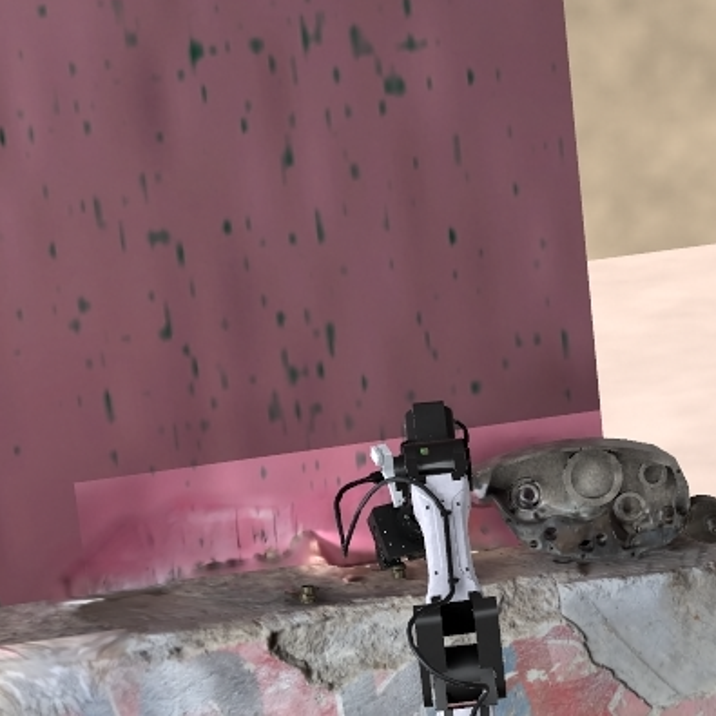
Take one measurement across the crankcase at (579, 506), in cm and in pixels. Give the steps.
Actual size ≈ 14.4 cm
Opposite edges: (577, 438), (582, 559)
Size in the image = √((582 − 577)² + (559 − 438)²) = 121 px
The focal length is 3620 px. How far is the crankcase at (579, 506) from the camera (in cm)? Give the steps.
Distance = focal length × actual size ÷ size in the image = 3620 × 14.4 ÷ 121 = 430.8 cm
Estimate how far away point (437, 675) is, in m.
3.77
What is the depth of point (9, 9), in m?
4.12
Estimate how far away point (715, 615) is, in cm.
424.9
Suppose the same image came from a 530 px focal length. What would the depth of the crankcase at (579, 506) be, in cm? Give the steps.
Distance = focal length × actual size ÷ size in the image = 530 × 14.4 ÷ 121 = 63.1 cm
